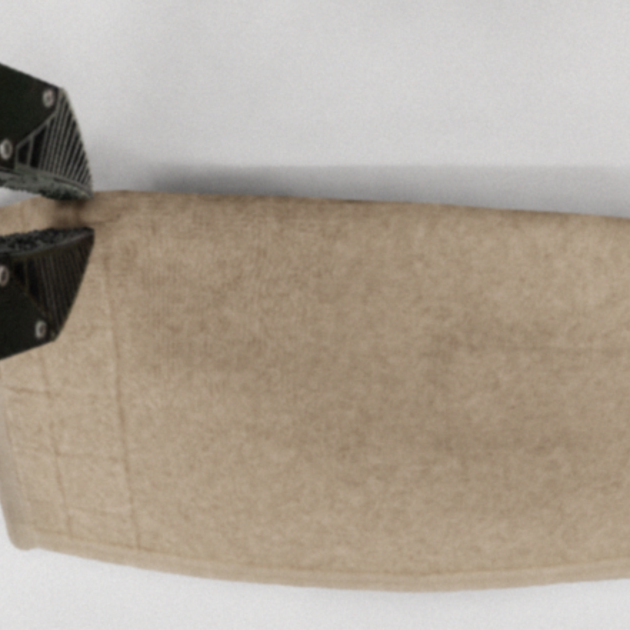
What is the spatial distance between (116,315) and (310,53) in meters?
0.121

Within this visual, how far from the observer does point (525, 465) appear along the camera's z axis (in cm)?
22.4

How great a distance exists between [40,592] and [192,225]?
22.1 cm

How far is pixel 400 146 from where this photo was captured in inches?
8.15

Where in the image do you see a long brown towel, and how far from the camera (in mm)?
(423,332), 209 mm

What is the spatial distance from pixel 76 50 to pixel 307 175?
0.104 metres

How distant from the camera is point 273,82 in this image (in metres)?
0.204

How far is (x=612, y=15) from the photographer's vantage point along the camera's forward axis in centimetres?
18.7

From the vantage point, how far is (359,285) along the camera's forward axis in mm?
207

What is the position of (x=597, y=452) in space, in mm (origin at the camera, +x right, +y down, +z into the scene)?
(114, 57, 223)

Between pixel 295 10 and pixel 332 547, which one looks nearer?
pixel 295 10

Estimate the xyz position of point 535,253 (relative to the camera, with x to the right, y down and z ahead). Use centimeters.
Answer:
(7.5, -2.0, 19.6)

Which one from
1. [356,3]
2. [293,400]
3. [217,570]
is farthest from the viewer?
[217,570]

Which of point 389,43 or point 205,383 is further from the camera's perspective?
point 205,383

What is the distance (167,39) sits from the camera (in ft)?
0.662

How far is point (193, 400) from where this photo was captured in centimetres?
22.8

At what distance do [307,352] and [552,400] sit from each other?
9.3cm

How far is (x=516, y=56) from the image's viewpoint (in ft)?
0.640
